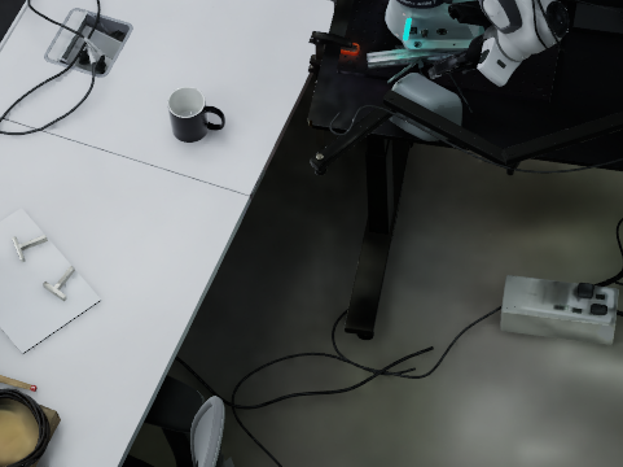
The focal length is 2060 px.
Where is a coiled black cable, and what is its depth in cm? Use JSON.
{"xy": [25, 400], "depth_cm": 405.8}
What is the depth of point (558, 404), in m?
4.92
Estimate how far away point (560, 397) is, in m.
4.93
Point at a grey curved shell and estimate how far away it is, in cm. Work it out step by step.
Location: (438, 94)
Opposite edges: (400, 79), (462, 111)
Size in pixels = sqrt((462 - 400)^2 + (111 - 79)^2) = 70 px
Real size ≈ 14.4 cm
Distance = focal length * real size / size in pixels = 2060 * 14.4 / 70 = 423.8 cm
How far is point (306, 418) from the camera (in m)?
4.91
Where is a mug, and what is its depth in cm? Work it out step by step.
Location: (180, 104)
Opposite edges: (180, 87), (204, 136)
Size in pixels = sqrt((204 - 180)^2 + (136 - 87)^2) = 55 px
Real size ≈ 12.1 cm
Distance = focal length * real size / size in pixels = 2060 * 12.1 / 55 = 453.2 cm
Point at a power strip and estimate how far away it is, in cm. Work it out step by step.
Location: (529, 296)
Opposite edges: (502, 302), (616, 316)
Size in pixels = sqrt((616 - 502)^2 + (316 - 302)^2) = 115 px
Real size ≈ 27.3 cm
Distance = focal length * real size / size in pixels = 2060 * 27.3 / 115 = 489.0 cm
